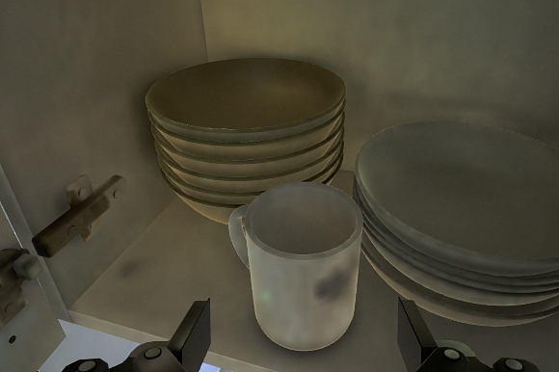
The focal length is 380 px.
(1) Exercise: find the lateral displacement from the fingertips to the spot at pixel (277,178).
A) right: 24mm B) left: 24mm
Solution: B
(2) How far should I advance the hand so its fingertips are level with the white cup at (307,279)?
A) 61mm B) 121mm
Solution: A
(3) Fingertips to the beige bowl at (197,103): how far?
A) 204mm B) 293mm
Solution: B
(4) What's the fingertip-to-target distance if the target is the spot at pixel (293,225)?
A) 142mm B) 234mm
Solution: A
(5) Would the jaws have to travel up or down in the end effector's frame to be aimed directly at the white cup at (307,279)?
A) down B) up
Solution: A
